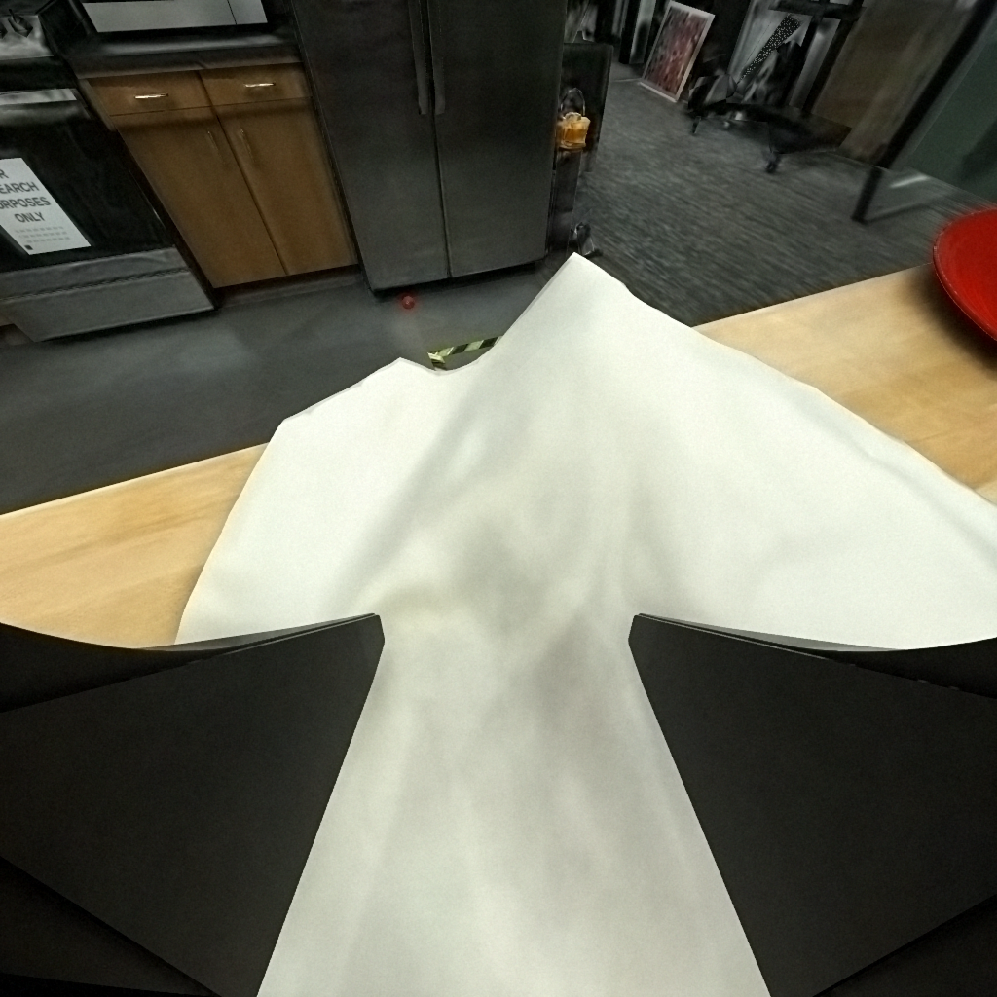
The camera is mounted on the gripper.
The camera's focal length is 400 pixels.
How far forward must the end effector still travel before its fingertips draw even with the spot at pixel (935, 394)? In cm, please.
16.4cm
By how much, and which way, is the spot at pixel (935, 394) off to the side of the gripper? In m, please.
right: 0.270m
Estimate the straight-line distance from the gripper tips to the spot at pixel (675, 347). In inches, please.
5.5in
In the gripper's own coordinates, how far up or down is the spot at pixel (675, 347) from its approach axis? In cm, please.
up: 6.1cm
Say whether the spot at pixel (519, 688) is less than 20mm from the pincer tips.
no
